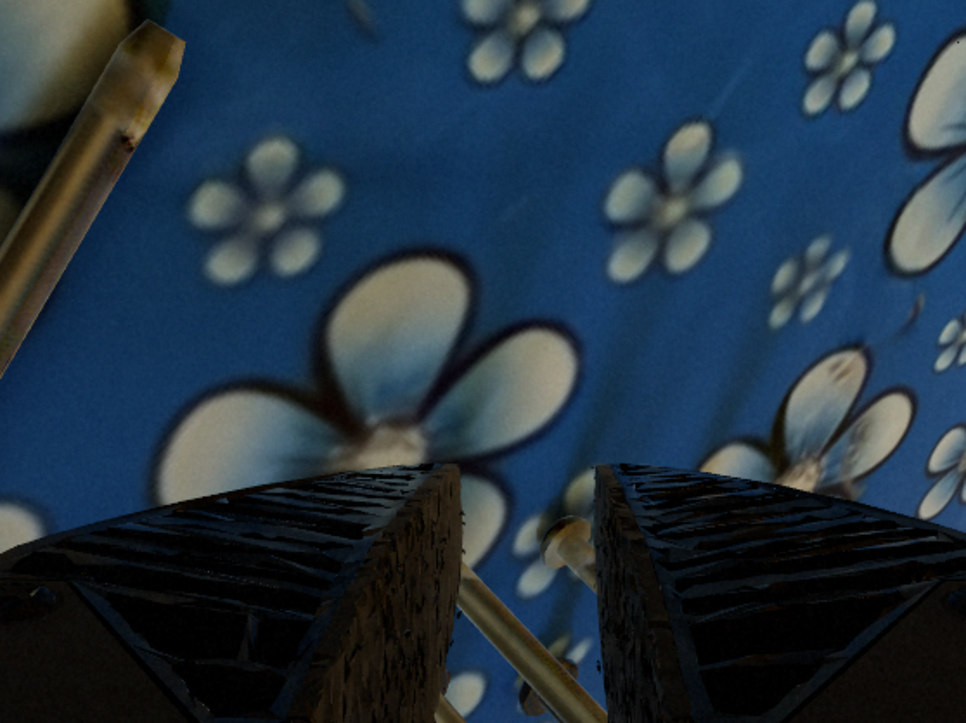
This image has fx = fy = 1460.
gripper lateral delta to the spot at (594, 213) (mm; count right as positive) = +7
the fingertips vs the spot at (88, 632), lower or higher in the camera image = higher
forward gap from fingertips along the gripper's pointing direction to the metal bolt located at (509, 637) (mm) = 33
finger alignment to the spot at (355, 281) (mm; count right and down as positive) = (-20, -19)
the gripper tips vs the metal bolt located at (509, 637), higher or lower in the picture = higher
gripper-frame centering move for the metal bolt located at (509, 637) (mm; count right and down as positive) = (-4, +29)
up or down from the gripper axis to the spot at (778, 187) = up
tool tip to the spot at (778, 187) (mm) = 82
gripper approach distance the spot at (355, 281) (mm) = 24
